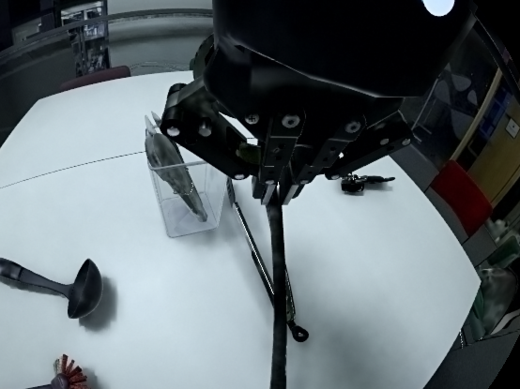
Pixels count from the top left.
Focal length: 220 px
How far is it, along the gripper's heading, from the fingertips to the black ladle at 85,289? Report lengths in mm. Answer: 89 mm
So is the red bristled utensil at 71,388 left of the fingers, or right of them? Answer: Left
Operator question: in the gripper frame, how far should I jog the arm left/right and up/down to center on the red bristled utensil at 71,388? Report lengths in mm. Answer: 228 mm to the left / 226 mm down
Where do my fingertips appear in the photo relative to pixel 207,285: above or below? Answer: Above
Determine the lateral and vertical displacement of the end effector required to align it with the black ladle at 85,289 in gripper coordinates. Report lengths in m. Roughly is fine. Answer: 0.22 m to the left / 0.09 m down
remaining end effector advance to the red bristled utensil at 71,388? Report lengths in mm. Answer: 63 mm
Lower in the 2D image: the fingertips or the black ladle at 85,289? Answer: The black ladle at 85,289
